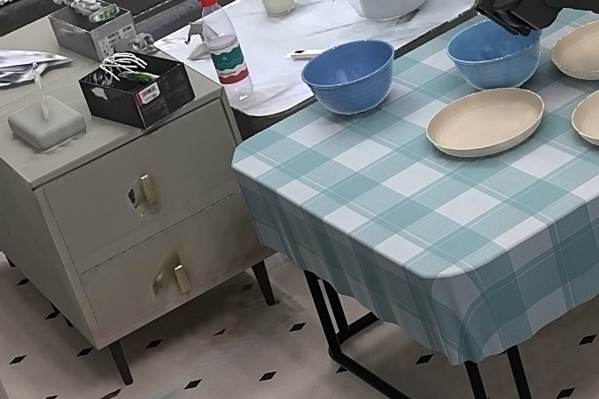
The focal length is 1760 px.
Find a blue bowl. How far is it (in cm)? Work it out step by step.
Location: (359, 83)
Endpoints: (301, 77), (393, 77)
Size in the image = 393 - 301 = 92 px
Physical size: about 16.4 cm
Distance from the camera = focal length * physical size / size in the image = 1760 * 16.4 / 92 = 313.7 cm
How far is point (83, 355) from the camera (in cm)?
351.3
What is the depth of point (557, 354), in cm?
307.8
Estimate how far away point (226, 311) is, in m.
3.512
